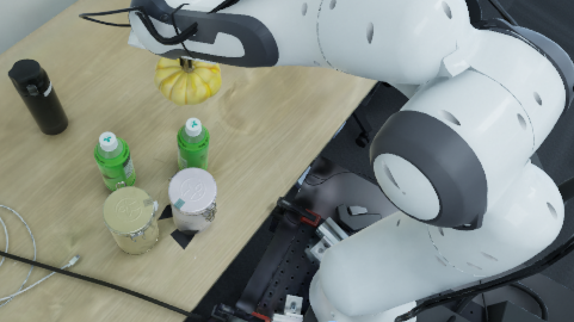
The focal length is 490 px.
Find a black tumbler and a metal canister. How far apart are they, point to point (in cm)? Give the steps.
Black tumbler: at (44, 107), depth ≈ 101.9 cm
Metal canister: at (133, 222), depth ≈ 90.3 cm
Offset in the image plane ≈ 30.7 cm
Depth offset = 101.9 − 90.3 = 11.6 cm
Distance = √(offset in the image plane² + depth offset²) = √(30.7² + 11.6²) = 32.8 cm
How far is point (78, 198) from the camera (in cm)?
107.1
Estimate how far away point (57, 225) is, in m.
1.04
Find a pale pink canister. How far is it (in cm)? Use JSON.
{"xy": [197, 203], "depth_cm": 94.0}
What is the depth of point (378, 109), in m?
2.23
